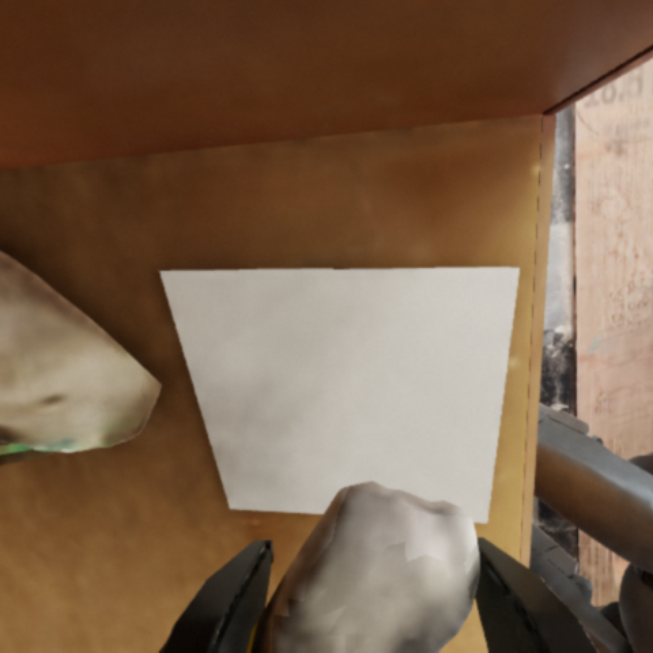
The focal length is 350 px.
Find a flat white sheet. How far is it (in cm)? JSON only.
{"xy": [361, 343], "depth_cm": 14.7}
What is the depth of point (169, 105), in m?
0.088
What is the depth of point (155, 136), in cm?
11.1
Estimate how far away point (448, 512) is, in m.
0.072
